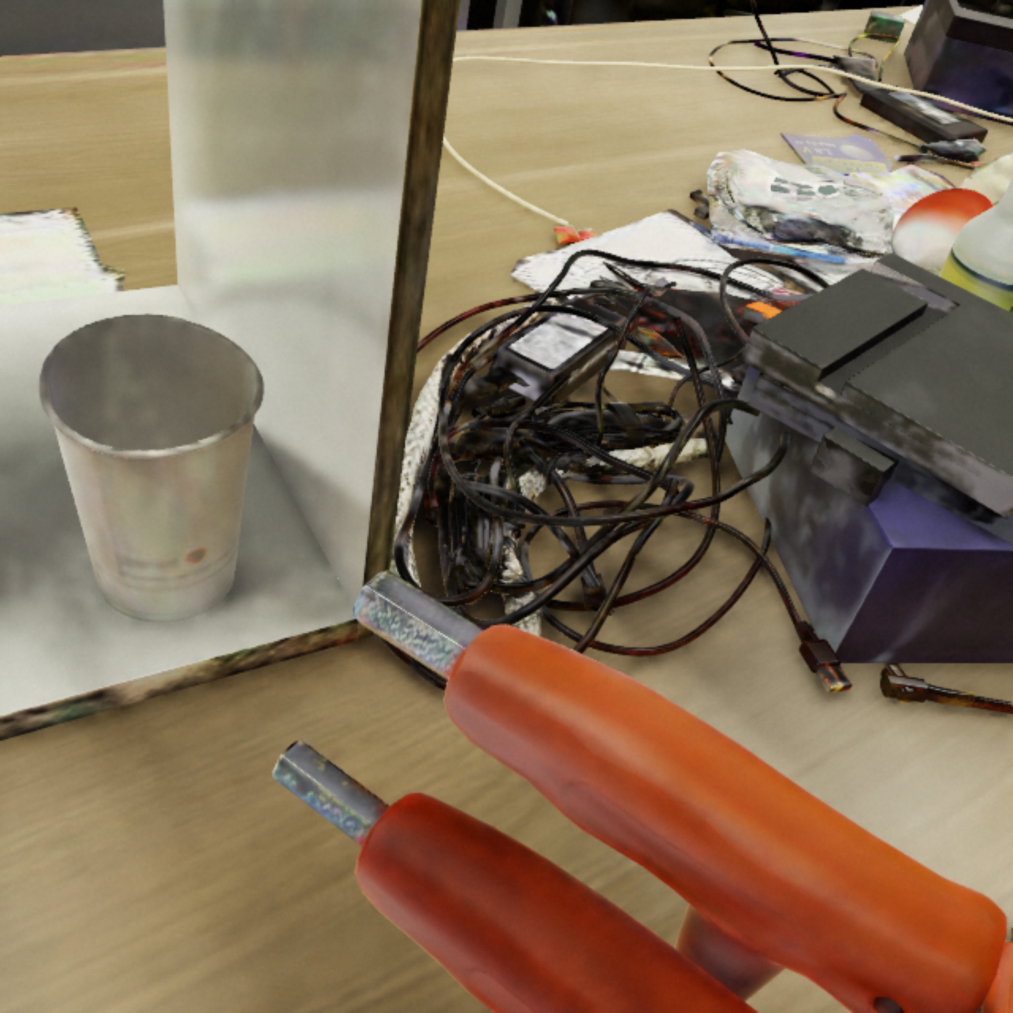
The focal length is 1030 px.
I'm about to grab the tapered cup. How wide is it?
73 millimeters
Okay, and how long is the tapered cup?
129 millimeters
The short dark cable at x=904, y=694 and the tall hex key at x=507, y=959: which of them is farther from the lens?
the short dark cable
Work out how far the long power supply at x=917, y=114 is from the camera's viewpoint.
1147 millimeters
